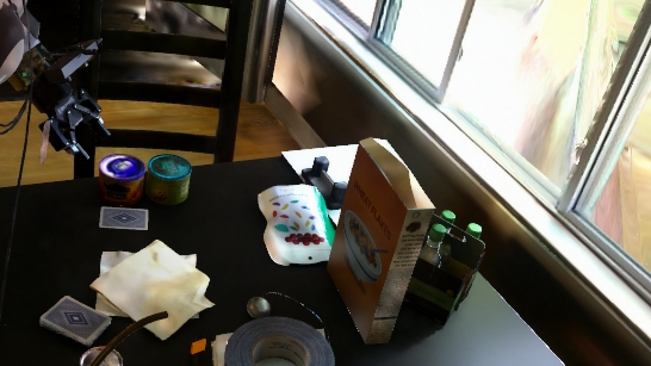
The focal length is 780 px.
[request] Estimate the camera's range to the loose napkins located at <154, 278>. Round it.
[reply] approx. 1.3 meters
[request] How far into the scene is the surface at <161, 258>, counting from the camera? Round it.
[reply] approx. 1.4 meters
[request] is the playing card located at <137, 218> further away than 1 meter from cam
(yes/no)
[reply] yes
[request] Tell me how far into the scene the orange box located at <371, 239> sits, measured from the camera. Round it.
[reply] approx. 1.3 meters
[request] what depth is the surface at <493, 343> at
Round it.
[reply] approx. 1.4 meters
